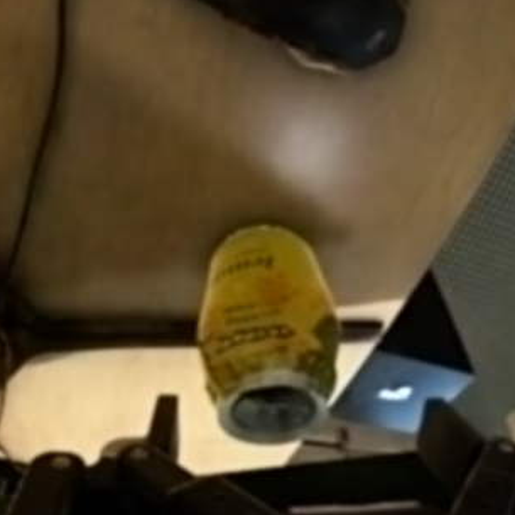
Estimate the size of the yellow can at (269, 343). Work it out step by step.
Physical size ≈ 12.5 cm
Edge pixels: (269, 226), (269, 445)
Apparent size = 445 - 226 = 219 px
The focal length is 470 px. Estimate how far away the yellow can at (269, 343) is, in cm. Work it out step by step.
Distance = focal length · physical size / apparent size = 470 · 12.5 / 219 = 26.8 cm
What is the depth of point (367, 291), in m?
0.33
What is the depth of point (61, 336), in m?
0.34
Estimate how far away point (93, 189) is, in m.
0.27
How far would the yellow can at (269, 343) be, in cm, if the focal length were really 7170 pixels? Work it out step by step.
Distance = focal length · physical size / apparent size = 7170 · 12.5 / 219 = 409.2 cm
